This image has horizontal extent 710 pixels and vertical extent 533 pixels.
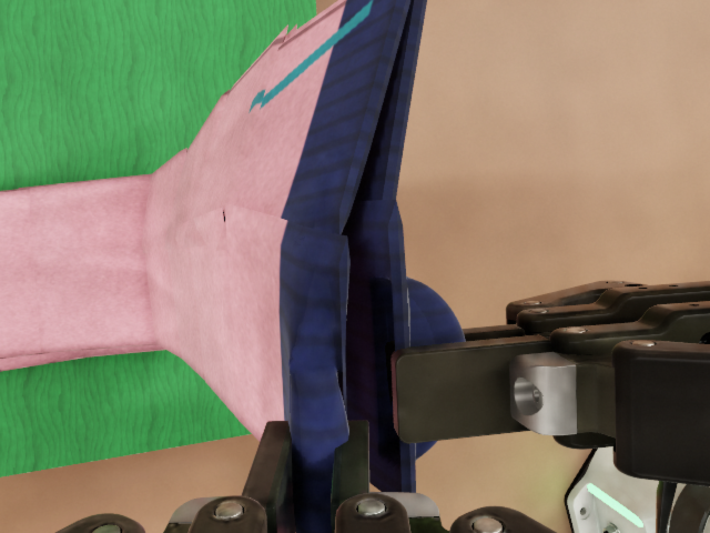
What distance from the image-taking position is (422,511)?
124mm

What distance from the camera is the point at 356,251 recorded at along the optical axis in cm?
18.0

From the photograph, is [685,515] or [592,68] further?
[592,68]

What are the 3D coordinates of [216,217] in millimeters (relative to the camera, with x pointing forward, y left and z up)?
(245, 48, 17)

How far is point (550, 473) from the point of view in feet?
2.472

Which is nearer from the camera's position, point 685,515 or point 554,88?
point 685,515

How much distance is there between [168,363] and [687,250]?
23.23 inches

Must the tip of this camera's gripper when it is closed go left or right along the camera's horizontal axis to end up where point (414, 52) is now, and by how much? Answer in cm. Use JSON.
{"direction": "right", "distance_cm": 2.3}

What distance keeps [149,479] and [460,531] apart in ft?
1.790

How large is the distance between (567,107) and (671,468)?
636 mm

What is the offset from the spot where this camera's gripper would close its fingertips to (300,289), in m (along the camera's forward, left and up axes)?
(0.007, 0.005, 0.039)

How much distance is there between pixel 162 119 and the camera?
50.5 centimetres

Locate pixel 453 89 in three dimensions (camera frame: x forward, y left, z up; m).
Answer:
(0.674, -0.094, 0.169)

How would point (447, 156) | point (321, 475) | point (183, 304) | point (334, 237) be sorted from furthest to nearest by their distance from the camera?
point (447, 156), point (183, 304), point (334, 237), point (321, 475)

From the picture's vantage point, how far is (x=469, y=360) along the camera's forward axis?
163mm

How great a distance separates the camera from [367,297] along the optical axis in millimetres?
177

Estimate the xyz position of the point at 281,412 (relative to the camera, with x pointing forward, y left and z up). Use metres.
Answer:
(0.196, 0.020, -0.041)

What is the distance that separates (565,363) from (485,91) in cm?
57.2

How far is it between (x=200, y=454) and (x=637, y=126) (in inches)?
21.99

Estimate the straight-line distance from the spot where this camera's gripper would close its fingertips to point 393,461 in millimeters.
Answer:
23

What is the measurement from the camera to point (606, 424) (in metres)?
0.153

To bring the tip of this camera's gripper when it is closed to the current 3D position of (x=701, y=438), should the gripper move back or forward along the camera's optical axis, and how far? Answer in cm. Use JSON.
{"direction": "back", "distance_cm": 2.3}

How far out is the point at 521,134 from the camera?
70.7 centimetres

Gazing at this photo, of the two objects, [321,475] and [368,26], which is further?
[368,26]

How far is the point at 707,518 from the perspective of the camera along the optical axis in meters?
0.641

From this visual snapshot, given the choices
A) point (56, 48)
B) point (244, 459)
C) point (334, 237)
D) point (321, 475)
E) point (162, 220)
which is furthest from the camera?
point (244, 459)

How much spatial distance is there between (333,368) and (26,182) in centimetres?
39.4
